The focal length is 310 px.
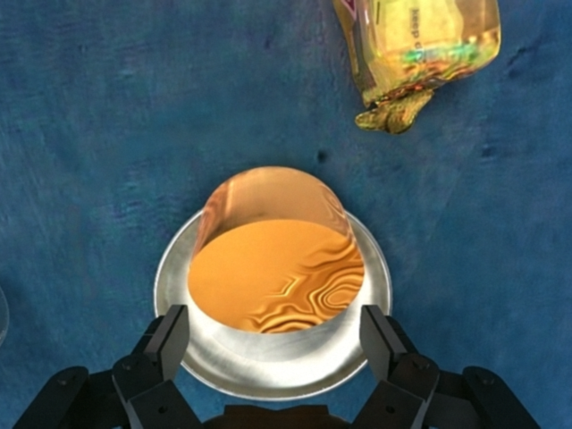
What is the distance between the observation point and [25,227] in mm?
173

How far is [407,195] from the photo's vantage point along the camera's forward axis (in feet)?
0.59

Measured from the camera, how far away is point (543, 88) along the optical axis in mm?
171

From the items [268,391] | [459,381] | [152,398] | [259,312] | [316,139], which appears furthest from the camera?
[268,391]

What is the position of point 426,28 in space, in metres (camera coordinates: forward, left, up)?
(0.118, -0.053, 0.070)

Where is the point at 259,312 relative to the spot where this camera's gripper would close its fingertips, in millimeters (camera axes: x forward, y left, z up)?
(-10, 7, 4)

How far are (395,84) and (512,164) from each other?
0.330 ft

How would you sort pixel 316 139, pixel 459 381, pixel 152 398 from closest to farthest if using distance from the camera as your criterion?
1. pixel 152 398
2. pixel 459 381
3. pixel 316 139

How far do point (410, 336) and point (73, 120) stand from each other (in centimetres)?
23.8

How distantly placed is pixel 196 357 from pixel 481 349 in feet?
0.60

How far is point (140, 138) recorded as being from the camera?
0.541 feet

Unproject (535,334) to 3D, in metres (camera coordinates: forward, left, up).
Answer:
(0.206, -0.161, -0.078)

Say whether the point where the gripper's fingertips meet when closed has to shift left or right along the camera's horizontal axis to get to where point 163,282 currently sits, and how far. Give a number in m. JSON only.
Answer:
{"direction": "left", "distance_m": 0.066}

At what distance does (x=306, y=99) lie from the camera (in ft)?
0.54

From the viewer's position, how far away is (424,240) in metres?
0.19

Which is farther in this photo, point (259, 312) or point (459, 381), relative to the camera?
point (259, 312)

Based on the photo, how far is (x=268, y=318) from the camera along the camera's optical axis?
152mm

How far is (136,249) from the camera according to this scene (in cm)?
17.9

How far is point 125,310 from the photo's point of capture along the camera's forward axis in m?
0.19

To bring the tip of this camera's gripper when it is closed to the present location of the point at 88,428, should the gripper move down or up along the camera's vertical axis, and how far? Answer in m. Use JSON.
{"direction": "down", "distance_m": 0.019}

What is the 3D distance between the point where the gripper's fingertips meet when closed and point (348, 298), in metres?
0.04

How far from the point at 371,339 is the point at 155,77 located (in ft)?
0.55

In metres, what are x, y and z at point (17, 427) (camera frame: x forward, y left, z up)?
(0.080, 0.073, -0.058)

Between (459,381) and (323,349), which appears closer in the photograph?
(459,381)

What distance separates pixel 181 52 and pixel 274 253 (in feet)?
0.38

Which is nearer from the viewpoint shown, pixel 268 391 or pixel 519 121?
pixel 519 121

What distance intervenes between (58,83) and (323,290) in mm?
172
